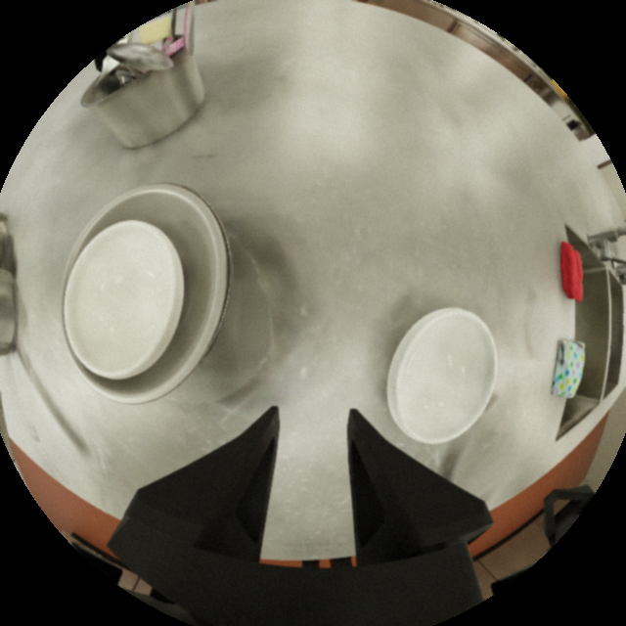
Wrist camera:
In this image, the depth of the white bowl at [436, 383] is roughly 8.2 inches.
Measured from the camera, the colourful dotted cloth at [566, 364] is 8.9 inches away.
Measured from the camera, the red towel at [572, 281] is 8.9 inches away.
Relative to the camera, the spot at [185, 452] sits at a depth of 7.4 inches.
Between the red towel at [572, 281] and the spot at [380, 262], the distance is 16.2 inches.
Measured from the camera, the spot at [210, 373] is 7.7 inches away.
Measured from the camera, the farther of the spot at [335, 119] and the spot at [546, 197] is the spot at [546, 197].
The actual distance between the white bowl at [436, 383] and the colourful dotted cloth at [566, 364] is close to 13.1 inches.
